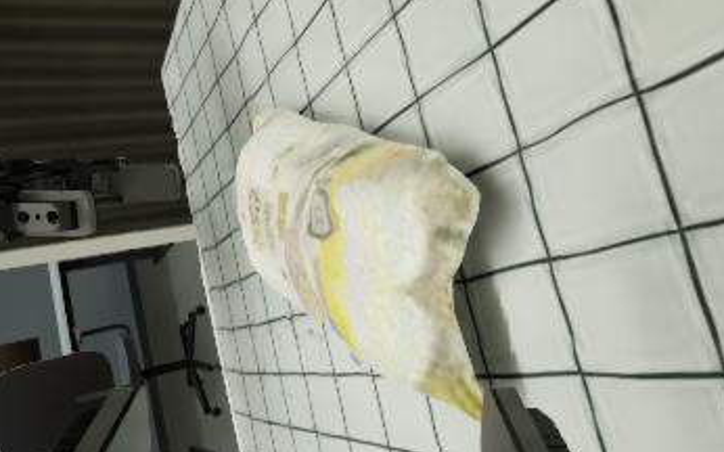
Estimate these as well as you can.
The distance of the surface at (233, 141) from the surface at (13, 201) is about 20 cm.
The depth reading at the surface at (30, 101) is 74 cm.
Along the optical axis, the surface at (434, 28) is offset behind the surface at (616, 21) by 7 cm.
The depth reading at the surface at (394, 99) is 28 cm.
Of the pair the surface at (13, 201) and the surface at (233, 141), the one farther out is the surface at (233, 141).
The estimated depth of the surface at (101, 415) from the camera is 14 cm.
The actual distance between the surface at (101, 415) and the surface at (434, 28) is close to 18 cm.
